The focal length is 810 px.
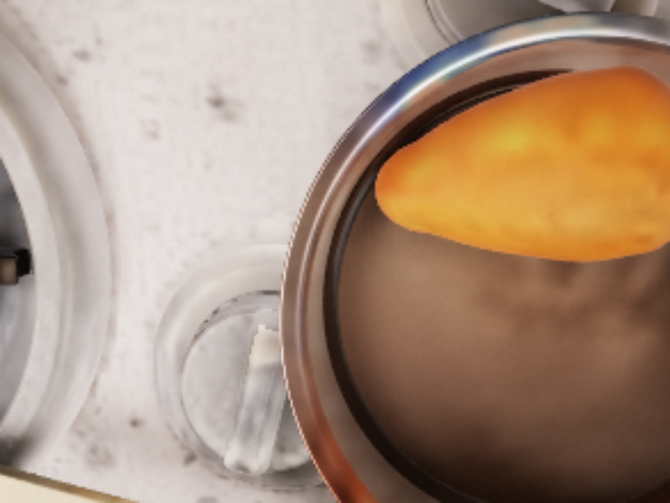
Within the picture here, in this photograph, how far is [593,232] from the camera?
4.94 inches

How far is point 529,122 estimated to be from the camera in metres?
0.126

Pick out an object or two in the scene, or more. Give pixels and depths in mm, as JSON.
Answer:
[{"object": "orange toy food", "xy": [545, 177], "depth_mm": 124}]

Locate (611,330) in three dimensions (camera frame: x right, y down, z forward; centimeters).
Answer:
(5.3, 1.5, 15.5)

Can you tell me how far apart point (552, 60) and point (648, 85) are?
0.022 meters

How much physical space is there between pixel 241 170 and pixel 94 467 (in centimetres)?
7.6

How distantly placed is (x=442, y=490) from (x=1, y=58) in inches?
4.79

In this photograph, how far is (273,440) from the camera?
166 mm

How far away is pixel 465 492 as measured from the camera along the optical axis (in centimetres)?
16.0

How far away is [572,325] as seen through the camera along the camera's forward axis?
156 millimetres

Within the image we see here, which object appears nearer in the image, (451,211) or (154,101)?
(451,211)

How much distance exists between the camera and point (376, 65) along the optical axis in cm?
16.3

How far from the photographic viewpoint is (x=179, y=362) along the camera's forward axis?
0.174m

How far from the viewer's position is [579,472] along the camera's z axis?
0.158 m

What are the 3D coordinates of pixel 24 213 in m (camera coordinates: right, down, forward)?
(-0.061, -0.008, 0.163)

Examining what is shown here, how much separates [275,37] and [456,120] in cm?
4.8
